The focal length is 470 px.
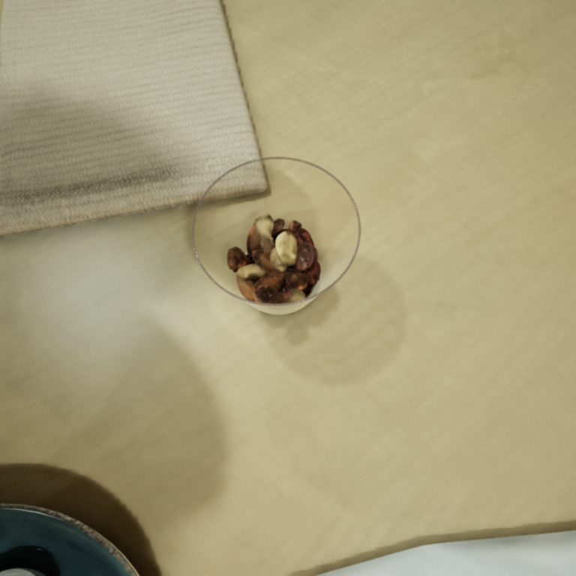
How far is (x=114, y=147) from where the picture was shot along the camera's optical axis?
337 millimetres

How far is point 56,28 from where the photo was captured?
0.372m

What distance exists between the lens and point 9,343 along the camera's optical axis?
0.968 feet

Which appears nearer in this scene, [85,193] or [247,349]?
[247,349]

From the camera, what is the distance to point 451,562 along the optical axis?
9.63 inches

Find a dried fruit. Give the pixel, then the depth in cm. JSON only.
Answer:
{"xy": [235, 254], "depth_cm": 28.2}

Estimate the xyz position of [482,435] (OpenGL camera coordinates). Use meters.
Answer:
(0.113, -0.086, -0.274)

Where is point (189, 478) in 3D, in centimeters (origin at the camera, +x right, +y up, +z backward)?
(-5.6, -10.8, -26.6)

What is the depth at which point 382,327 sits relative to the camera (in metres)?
0.297

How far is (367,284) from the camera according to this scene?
0.308 m

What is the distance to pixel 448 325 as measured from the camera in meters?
0.298

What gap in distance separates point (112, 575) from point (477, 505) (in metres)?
0.198

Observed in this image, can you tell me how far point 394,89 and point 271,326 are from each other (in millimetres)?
212

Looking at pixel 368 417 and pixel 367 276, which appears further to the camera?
pixel 367 276

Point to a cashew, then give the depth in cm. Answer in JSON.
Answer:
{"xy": [245, 271], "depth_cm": 27.8}

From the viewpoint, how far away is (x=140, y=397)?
11.13 inches

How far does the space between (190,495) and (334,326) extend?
0.129 meters

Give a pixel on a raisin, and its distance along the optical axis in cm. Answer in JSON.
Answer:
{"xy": [305, 264], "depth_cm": 27.8}

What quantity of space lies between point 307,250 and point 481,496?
17.0cm

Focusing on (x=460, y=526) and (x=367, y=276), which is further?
(x=367, y=276)
